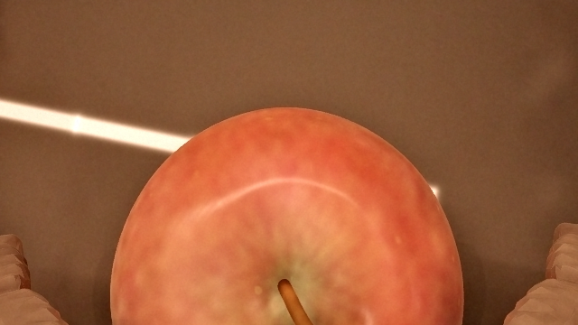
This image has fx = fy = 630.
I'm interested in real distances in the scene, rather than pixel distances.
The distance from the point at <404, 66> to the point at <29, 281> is 128 mm.
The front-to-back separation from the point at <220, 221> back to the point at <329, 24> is 81 mm.
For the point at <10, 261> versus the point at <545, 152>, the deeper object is the point at <545, 152>.
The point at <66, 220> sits 189 mm from the camera.
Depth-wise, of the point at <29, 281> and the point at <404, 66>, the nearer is the point at <29, 281>.
